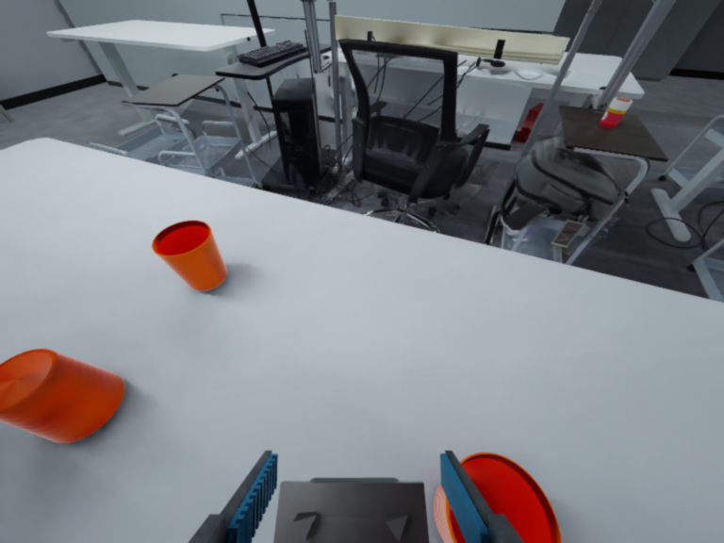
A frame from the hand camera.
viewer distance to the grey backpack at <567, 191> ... 89.9 cm.
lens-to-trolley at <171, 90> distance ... 119.5 cm.
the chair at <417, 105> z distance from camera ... 95.7 cm.
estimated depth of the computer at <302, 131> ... 151.0 cm.
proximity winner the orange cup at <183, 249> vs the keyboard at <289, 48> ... The orange cup.
